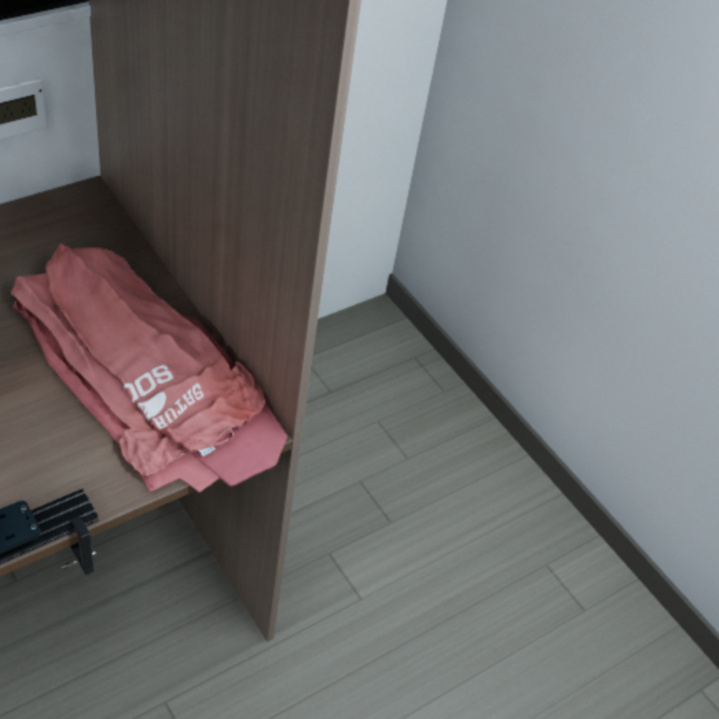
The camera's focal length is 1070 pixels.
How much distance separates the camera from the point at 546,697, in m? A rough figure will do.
2.4 meters
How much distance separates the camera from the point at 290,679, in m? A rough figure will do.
2.4 meters
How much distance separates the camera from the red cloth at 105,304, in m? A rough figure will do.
2.0 meters
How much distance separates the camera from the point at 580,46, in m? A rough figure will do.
2.2 meters
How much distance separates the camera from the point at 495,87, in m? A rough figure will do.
2.5 meters
